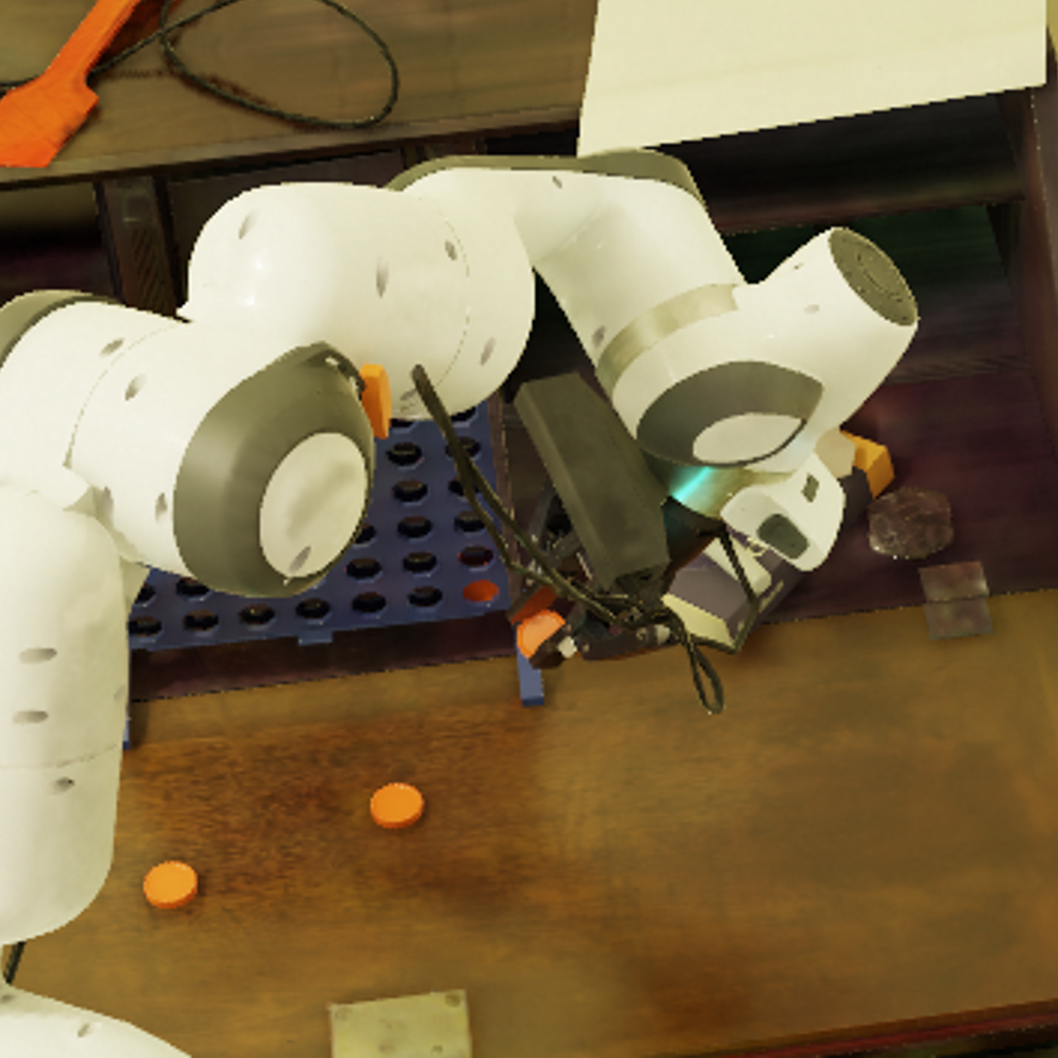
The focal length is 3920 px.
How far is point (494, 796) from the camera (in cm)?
243.3
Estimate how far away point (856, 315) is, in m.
2.140
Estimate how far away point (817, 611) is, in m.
2.543
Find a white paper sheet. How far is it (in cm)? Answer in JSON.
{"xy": [697, 58], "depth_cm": 256.4}
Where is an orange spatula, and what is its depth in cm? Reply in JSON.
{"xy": [40, 132], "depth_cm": 251.0}
